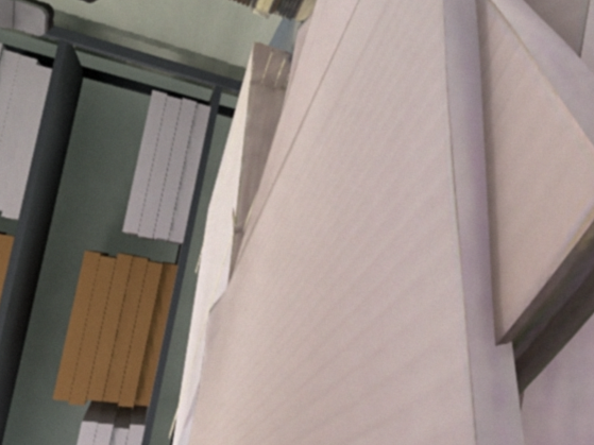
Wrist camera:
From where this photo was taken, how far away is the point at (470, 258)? 95 mm
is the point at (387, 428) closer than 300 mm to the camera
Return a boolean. true
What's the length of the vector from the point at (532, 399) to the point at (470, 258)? 37 mm
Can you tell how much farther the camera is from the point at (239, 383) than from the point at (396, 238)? 168 mm
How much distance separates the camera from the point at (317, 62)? 308 mm
